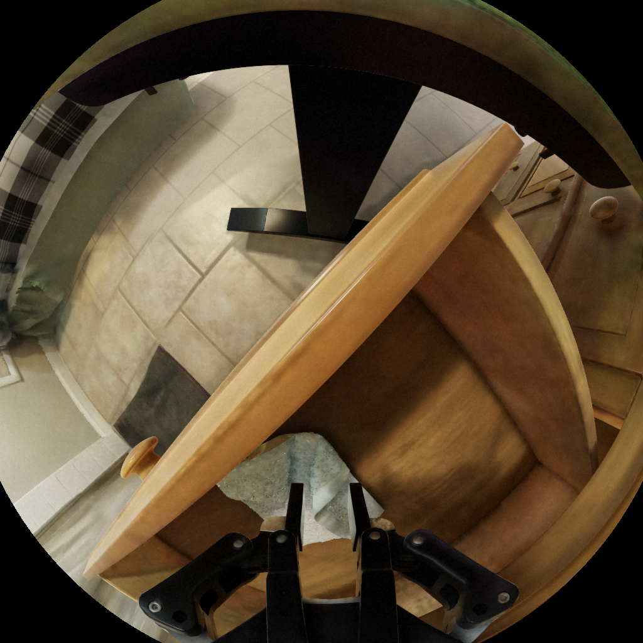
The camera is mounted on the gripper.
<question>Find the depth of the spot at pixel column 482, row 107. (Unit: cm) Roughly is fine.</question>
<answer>10 cm</answer>
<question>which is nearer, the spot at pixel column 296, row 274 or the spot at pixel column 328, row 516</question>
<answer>the spot at pixel column 328, row 516</answer>
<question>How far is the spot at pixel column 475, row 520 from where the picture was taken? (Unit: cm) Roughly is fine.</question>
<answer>22 cm</answer>
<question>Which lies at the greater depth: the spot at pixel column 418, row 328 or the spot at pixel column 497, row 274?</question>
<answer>the spot at pixel column 418, row 328</answer>
